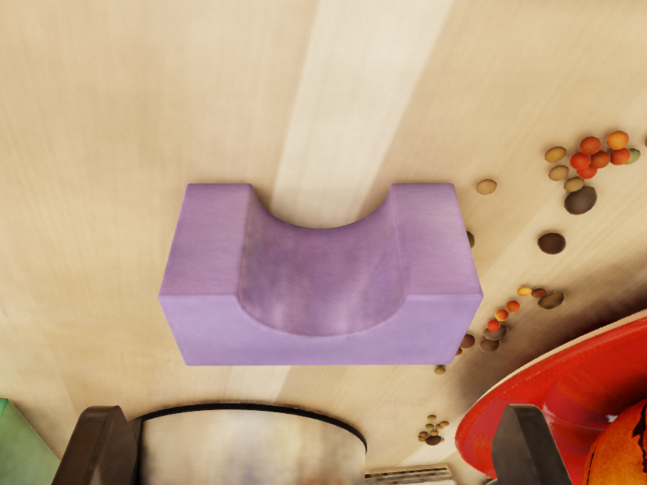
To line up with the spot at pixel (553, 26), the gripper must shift right.
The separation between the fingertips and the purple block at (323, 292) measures 2 cm.
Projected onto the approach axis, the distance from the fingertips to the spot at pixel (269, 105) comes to 4 cm.
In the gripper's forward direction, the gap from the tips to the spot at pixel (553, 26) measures 3 cm.
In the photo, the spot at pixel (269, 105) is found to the left of the gripper.
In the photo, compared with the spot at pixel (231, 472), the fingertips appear higher.
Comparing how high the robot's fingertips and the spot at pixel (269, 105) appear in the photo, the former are lower.
